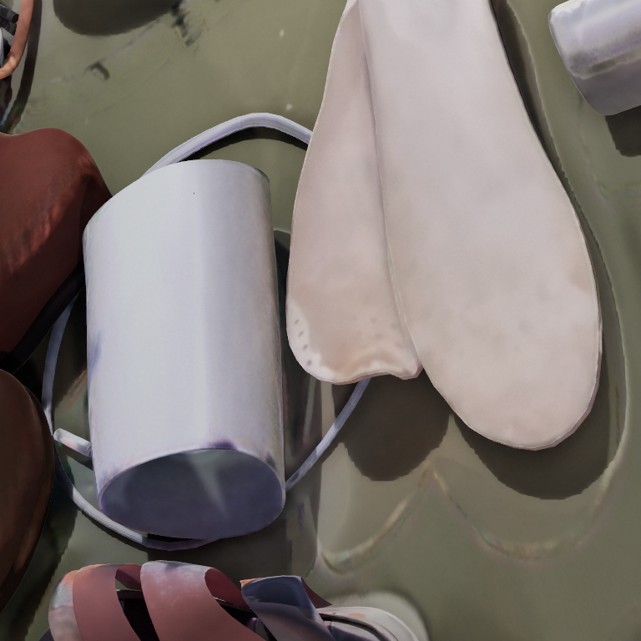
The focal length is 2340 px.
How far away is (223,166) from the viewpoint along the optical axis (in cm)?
90.2

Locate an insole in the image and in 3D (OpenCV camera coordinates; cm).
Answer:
[475, 195], at (5.8, -4.7, 88.1)

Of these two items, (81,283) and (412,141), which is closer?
(412,141)

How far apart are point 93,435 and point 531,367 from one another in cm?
16.8

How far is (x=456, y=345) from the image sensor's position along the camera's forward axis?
0.867 metres

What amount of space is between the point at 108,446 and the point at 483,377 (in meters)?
0.143

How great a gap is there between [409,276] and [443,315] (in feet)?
0.069

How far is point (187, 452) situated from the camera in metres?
0.925

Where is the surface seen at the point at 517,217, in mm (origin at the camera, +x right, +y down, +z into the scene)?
(74, -39, 875)

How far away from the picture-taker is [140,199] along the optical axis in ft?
2.958

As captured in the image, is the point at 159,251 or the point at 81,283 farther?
the point at 81,283

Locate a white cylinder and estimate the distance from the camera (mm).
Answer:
(160, 256), 887 mm

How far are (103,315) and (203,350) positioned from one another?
0.159 ft

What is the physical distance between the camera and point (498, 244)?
0.875 meters

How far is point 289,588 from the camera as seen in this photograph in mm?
822

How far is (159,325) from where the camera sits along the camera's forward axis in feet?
2.878

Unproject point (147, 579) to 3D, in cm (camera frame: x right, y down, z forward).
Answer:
(-6.2, 9.3, 84.0)

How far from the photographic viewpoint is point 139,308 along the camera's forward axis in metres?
0.883
